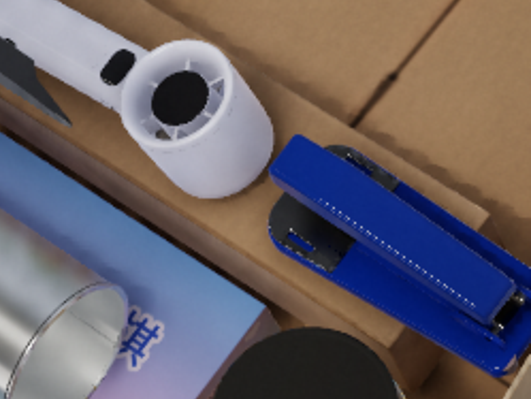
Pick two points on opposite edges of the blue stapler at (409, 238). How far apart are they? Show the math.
Actual size: about 5.5 cm
Opposite edges: (371, 305), (432, 200)
Size in pixels = sqrt((432 - 371)^2 + (305 - 200)^2) = 121 px
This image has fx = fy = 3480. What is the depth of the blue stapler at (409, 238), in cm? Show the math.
Depth = focal length * actual size / size in pixels = 3480 * 5.5 / 121 = 158.2 cm
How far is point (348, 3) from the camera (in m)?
1.694
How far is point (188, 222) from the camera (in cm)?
161.2
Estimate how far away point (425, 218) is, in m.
1.519
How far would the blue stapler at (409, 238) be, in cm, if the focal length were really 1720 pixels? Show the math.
Depth = focal length * actual size / size in pixels = 1720 * 5.5 / 121 = 78.2 cm
